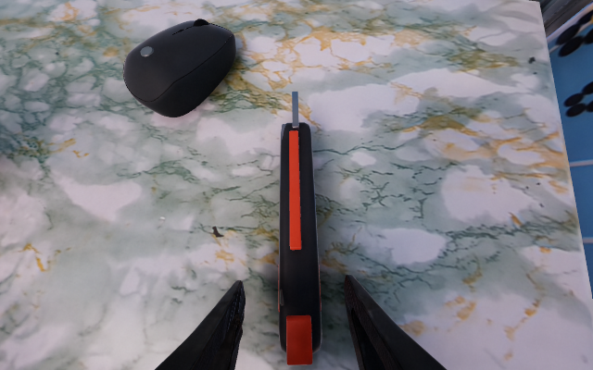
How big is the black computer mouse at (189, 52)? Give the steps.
True span: about 8.7 cm
Edges: (140, 102), (217, 25)
Span in the image = sqrt((217 - 140)^2 + (102 - 25)^2) = 109 px
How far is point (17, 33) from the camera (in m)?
0.18
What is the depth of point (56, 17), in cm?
18.6
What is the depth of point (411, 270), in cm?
10.8
